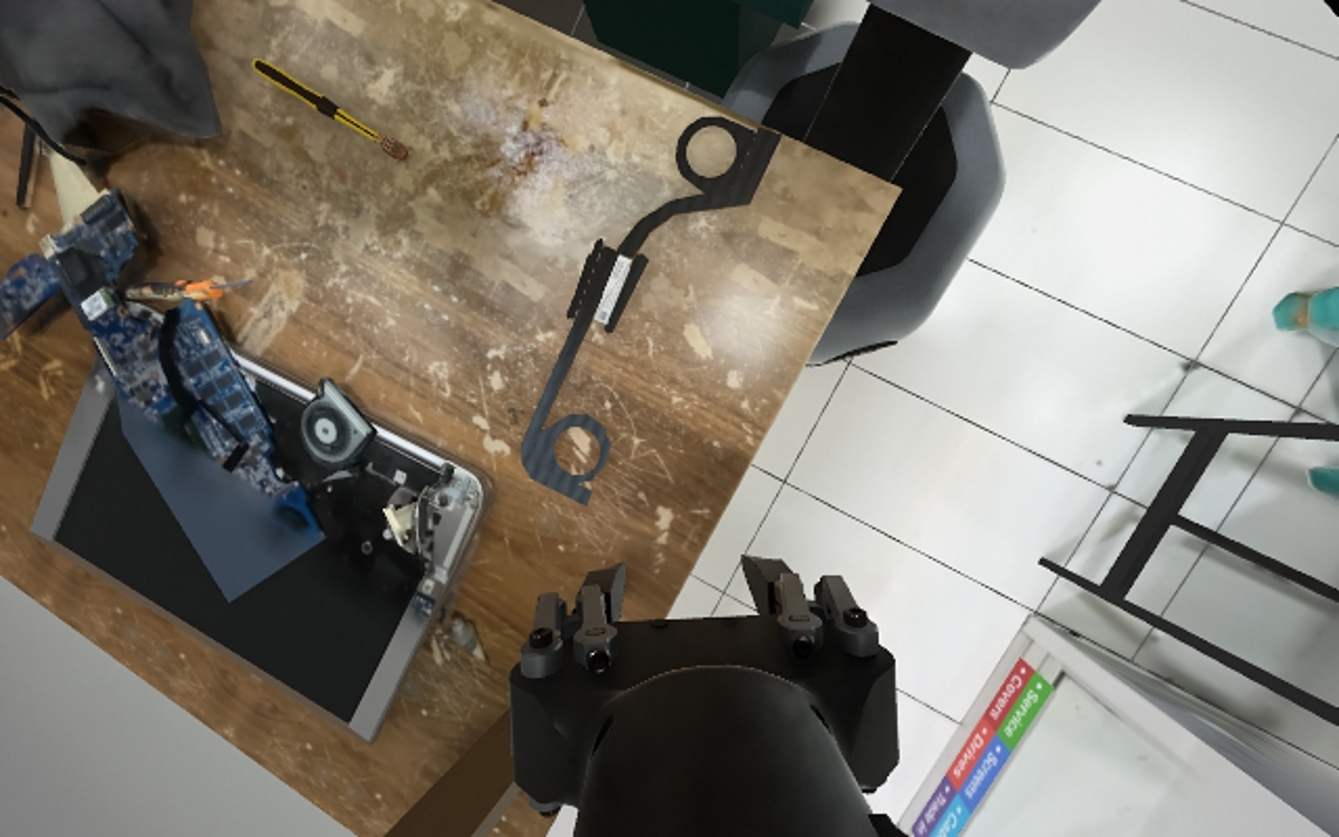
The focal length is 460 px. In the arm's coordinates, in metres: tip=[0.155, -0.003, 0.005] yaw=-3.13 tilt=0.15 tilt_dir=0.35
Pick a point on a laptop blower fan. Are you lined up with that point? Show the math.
Laptop blower fan: at (329, 415)
Spot straight below the gripper: (696, 516)
Gap right in the image: about -0.254 m
Gap up in the image: about 0.083 m
Image right, in the arm's axes = (cos(yaw), sin(yaw)) = (cos(-3.13), sin(-3.13)) = (-1.000, -0.012)
Image up, in the arm's axes = (-sin(yaw), cos(yaw)) = (0.012, -1.000)
Move = gap right * image right + gap up * image up = -0.254 * (-1.000, -0.012) + 0.083 * (0.012, -1.000) = (0.255, -0.080) m
New position = tip + move = (0.155, -0.003) + (0.255, -0.080) = (0.410, -0.083) m
Distance to move = sqrt(0.255^2 + (-0.080)^2) = 0.267 m
Lined up (within 0.02 m)? 0.267 >= 0.02, so no
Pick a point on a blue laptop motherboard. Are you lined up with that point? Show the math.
Blue laptop motherboard: at (185, 415)
Spot straight below the gripper: (696, 516)
Gap right in the image: about -0.380 m
Gap up in the image: about 0.089 m
Image right, in the arm's axes = (cos(yaw), sin(yaw)) = (cos(-3.13), sin(-3.13)) = (-1.000, -0.012)
Image up, in the arm's axes = (-sin(yaw), cos(yaw)) = (0.012, -1.000)
Move = gap right * image right + gap up * image up = -0.380 * (-1.000, -0.012) + 0.089 * (0.012, -1.000) = (0.381, -0.084) m
New position = tip + move = (0.155, -0.003) + (0.381, -0.084) = (0.536, -0.087) m
Distance to move = sqrt(0.381^2 + (-0.084)^2) = 0.390 m
Lined up (within 0.02 m)? 0.390 >= 0.02, so no
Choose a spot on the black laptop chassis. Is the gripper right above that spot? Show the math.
Black laptop chassis: at (373, 586)
Spot straight below the gripper: (696, 516)
Gap right in the image: about -0.240 m
Gap up in the image: about -0.044 m
Image right, in the arm's axes = (cos(yaw), sin(yaw)) = (cos(-3.13), sin(-3.13)) = (-1.000, -0.012)
Image up, in the arm's axes = (-sin(yaw), cos(yaw)) = (0.012, -1.000)
Move = gap right * image right + gap up * image up = -0.240 * (-1.000, -0.012) + (-0.044) * (0.012, -1.000) = (0.239, 0.047) m
New position = tip + move = (0.155, -0.003) + (0.239, 0.047) = (0.394, 0.044) m
Distance to move = sqrt(0.239^2 + 0.047^2) = 0.244 m
Lined up (within 0.02 m)? 0.244 >= 0.02, so no
